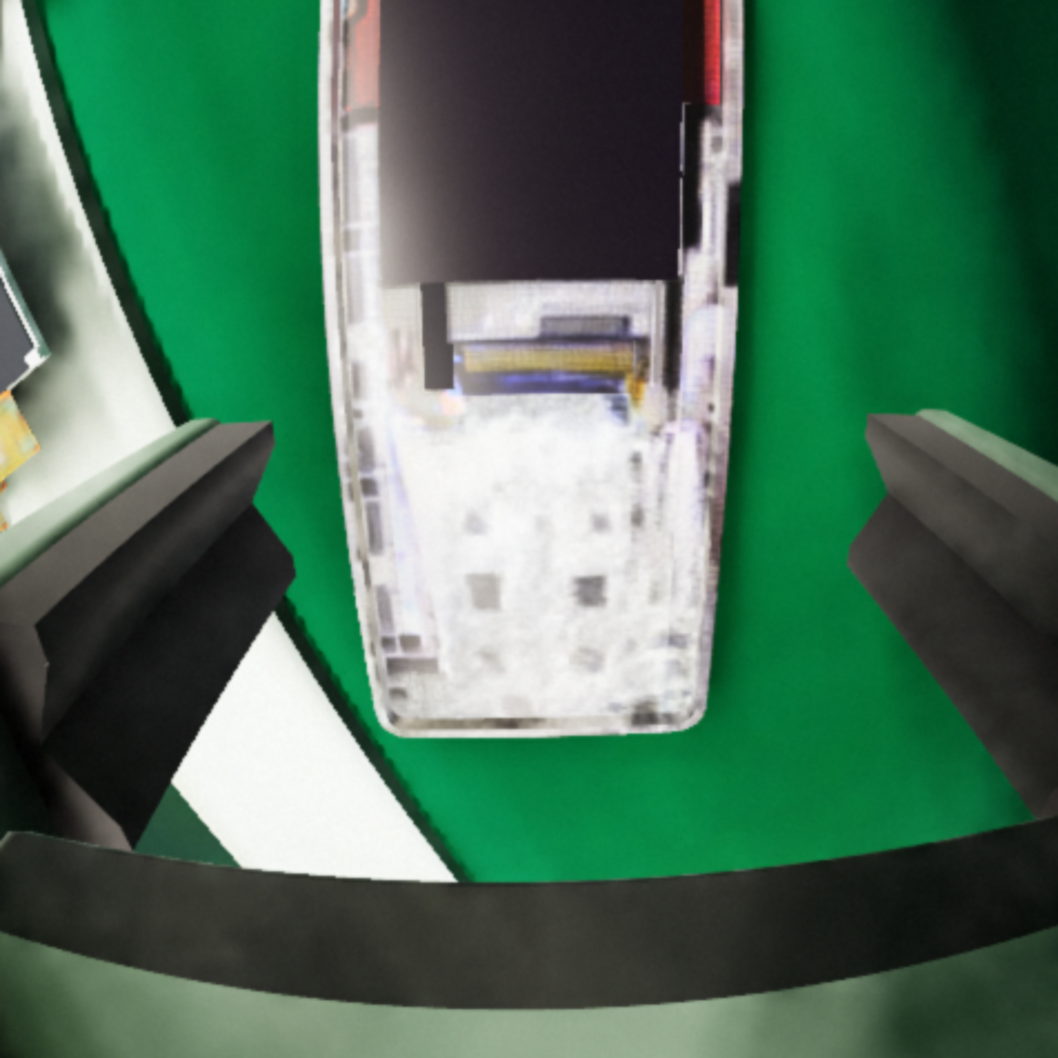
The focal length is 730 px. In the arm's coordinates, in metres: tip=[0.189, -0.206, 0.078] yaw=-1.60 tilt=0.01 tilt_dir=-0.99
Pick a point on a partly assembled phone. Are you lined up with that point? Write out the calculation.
Partly assembled phone: at (536, 343)
Spot straight below the gripper: (569, 449)
Offset right in the image ≈ -0.004 m
Offset up in the image ≈ 0.015 m
Image right, in the arm's axes = (cos(yaw), sin(yaw)) = (cos(-1.60), sin(-1.60)) = (-0.029, -1.000)
Image up, in the arm's axes = (-sin(yaw), cos(yaw)) = (1.000, -0.029)
Move = offset right × image right + offset up × image up = -0.004 × (-0.029, -1.000) + 0.015 × (1.000, -0.029) = (0.015, 0.004) m
Target = tip + move = (0.189, -0.206) + (0.015, 0.004) = (0.204, -0.202) m
Length of the move = √(0.015² + 0.004²) = 0.016 m
Lined up (within 0.02 m)? 0.016 < 0.02, so yes
